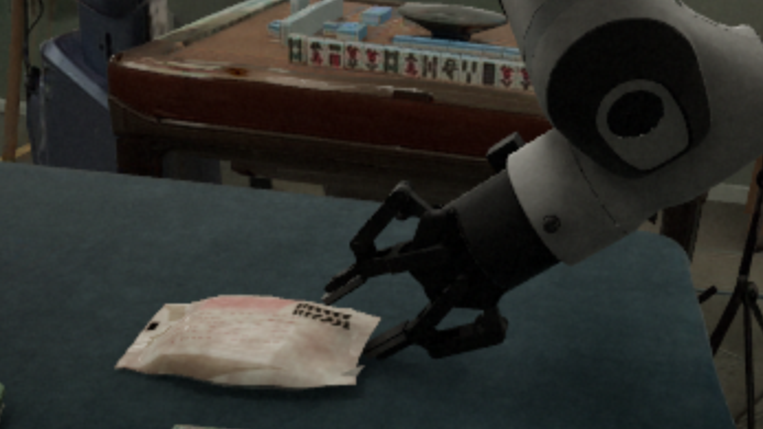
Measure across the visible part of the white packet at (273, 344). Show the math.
Physical size ≈ 16.6 cm
Edges: (143, 331), (360, 353)
Size in pixels = √((360 - 143)² + (353 - 331)²) = 218 px
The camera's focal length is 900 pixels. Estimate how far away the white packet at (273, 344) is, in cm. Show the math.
Distance = focal length × physical size / size in pixels = 900 × 16.6 / 218 = 68.5 cm
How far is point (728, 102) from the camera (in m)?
0.535
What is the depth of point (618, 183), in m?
0.569
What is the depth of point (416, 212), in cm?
63.2
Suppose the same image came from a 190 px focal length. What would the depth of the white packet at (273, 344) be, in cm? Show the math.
Distance = focal length × physical size / size in pixels = 190 × 16.6 / 218 = 14.5 cm
